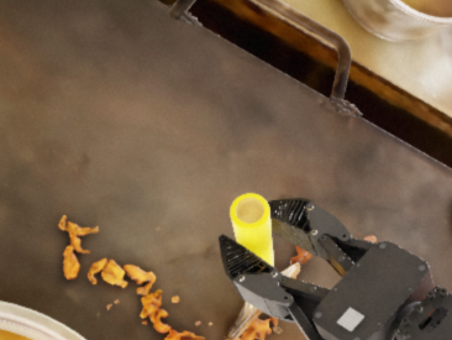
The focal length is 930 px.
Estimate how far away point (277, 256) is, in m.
0.87
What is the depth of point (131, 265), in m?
0.82
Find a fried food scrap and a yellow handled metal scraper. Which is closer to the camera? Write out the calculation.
Fried food scrap: pixel (261, 325), depth ≈ 85.3 cm
Yellow handled metal scraper: pixel (245, 216), depth ≈ 67.3 cm
Compare the depths: 67.3 < 85.3
Closer: yellow handled metal scraper
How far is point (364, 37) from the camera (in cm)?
95.1
